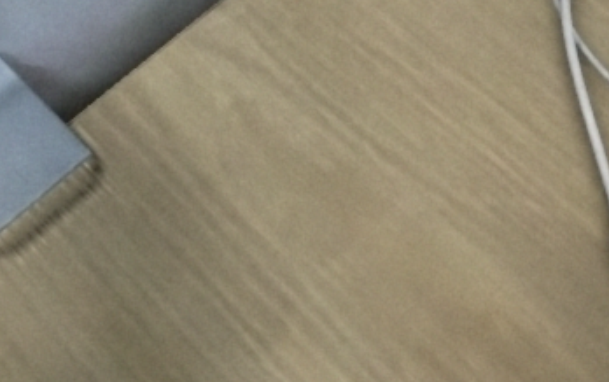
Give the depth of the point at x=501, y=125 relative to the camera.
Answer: 37.0cm
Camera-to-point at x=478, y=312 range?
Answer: 34.3cm
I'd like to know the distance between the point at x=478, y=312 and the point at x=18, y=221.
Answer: 18.8cm
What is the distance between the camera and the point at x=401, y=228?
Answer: 35.6cm
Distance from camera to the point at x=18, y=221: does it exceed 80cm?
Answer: No
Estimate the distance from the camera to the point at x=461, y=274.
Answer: 34.8cm
